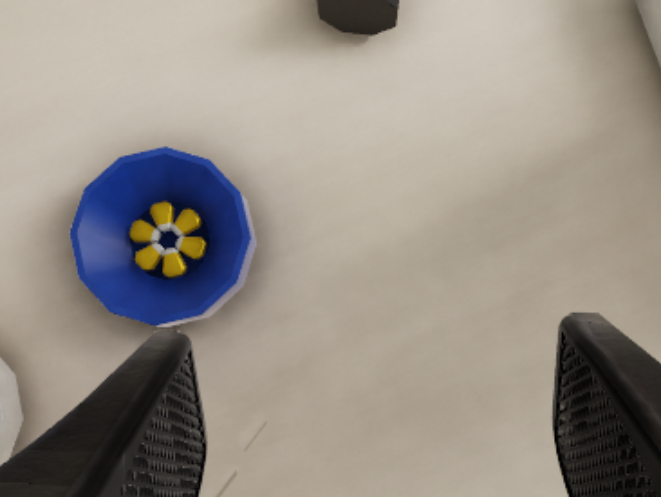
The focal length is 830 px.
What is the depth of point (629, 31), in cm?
30.5
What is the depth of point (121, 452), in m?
0.091
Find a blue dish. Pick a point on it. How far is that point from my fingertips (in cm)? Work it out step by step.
Where the fingertips would meet: pixel (378, 372), depth ≈ 12.7 cm
Blue dish: pixel (150, 170), depth ≈ 28.0 cm
Forward = object depth - fingertip depth = 28.0 - 12.7 = 15.3 cm
Right of the fingertips ≈ -7.7 cm
Down from the fingertips ≈ -4.8 cm
Distance = sqrt(forward^2 + right^2 + down^2) = sqrt(15.3^2 + (-7.7)^2 + (-4.8)^2) = 17.8 cm
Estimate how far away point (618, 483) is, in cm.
10.1
